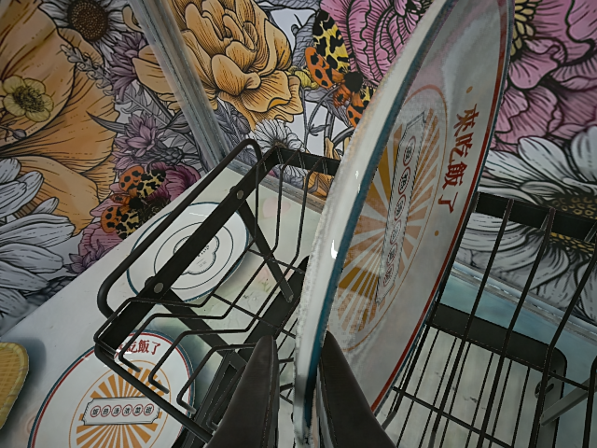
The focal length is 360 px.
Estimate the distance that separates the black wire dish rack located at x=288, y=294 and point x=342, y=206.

Approximately 36.6 centimetres

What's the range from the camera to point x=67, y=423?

Approximately 43.7 centimetres

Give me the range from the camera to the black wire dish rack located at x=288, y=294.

Approximately 42.7 centimetres

